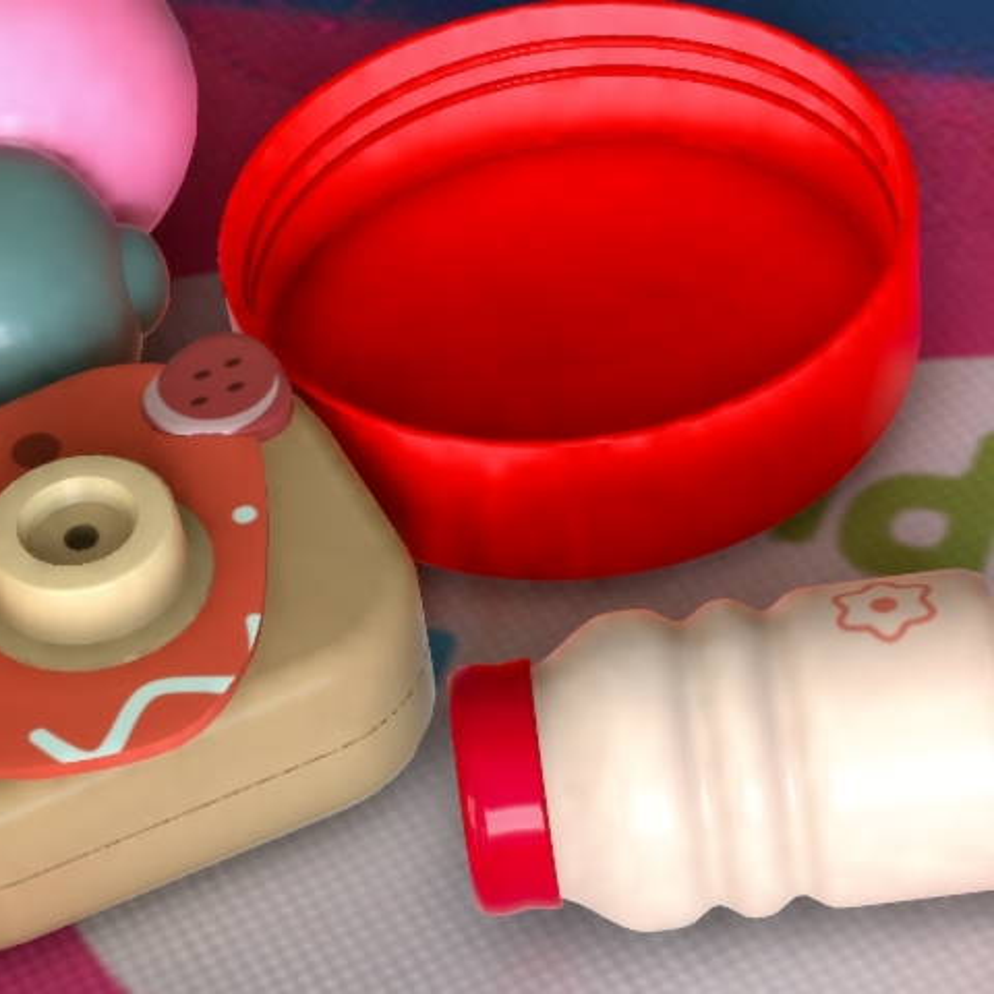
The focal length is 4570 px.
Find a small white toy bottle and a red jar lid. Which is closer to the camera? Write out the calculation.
Small white toy bottle: pixel (645, 761), depth ≈ 36.2 cm
Red jar lid: pixel (661, 179), depth ≈ 44.8 cm
Compare the depths: 36.2 < 44.8
Answer: small white toy bottle
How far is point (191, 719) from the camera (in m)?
0.378
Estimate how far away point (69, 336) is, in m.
0.413
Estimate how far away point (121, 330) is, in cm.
41.9
